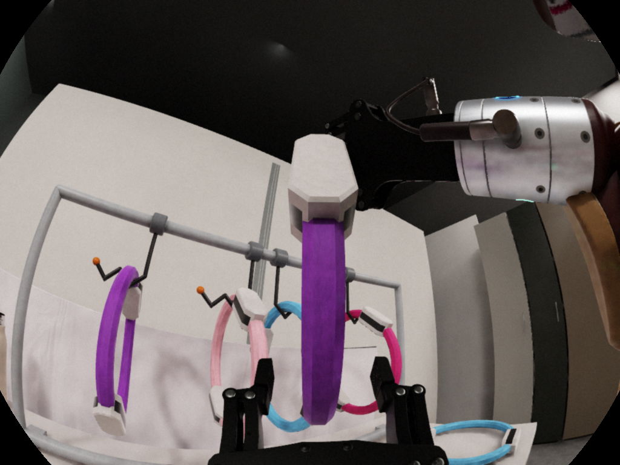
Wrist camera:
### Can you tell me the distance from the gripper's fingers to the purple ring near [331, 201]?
9.2 centimetres

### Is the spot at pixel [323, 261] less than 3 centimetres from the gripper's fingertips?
No

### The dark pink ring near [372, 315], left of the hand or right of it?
Right

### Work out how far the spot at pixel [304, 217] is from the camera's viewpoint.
12.7 centimetres

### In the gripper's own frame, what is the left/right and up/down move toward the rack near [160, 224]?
Left by 27.8 centimetres, up by 0.9 centimetres

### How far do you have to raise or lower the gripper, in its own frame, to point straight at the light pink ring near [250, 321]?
Down by 11.4 centimetres

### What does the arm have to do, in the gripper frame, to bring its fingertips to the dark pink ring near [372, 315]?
Right by 13.7 centimetres, down by 23.3 centimetres, forward by 34.6 centimetres

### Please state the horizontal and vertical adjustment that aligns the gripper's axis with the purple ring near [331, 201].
Right by 0.3 centimetres, up by 8.9 centimetres

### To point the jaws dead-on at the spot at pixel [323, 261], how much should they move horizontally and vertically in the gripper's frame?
Left by 0.1 centimetres, up by 6.1 centimetres

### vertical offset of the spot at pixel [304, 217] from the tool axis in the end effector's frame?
Up by 7.8 centimetres

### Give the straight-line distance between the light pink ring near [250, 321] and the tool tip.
23.3 centimetres

